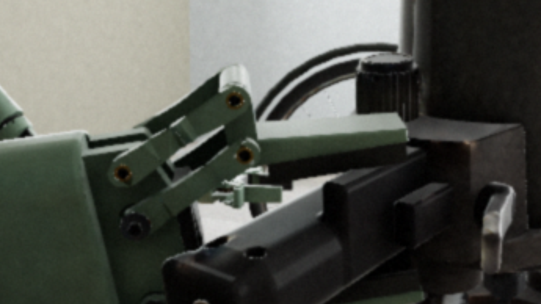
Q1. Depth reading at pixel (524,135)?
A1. 32.5 cm

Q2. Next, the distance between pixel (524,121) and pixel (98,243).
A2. 16.7 cm

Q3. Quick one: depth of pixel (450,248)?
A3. 31.8 cm

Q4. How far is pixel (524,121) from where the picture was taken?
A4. 32.3 cm

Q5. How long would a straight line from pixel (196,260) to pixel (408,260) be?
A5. 9.5 cm

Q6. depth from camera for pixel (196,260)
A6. 27.0 cm

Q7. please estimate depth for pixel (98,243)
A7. 29.2 cm

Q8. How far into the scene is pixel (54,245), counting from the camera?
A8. 28.9 cm

